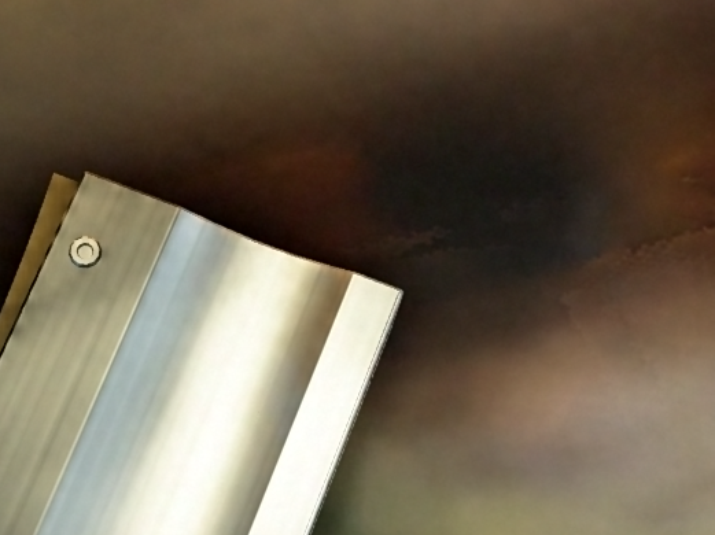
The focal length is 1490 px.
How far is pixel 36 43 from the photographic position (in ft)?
0.698

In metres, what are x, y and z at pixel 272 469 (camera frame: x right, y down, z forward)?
(-0.010, 0.024, 0.179)

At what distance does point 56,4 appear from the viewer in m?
0.215

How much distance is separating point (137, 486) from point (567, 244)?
0.225ft

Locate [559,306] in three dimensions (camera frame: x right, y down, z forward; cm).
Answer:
(2.7, 0.5, 20.4)

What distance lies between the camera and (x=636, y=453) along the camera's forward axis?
198 millimetres

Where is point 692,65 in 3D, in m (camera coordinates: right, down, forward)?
(0.047, -0.028, 0.218)

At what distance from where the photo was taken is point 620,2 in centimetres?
22.0

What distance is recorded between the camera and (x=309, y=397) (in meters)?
0.183

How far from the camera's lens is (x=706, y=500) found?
19.7 centimetres

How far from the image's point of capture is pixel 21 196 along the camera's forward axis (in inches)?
8.07

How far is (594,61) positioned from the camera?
0.217 m

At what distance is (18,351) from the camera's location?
0.596 feet
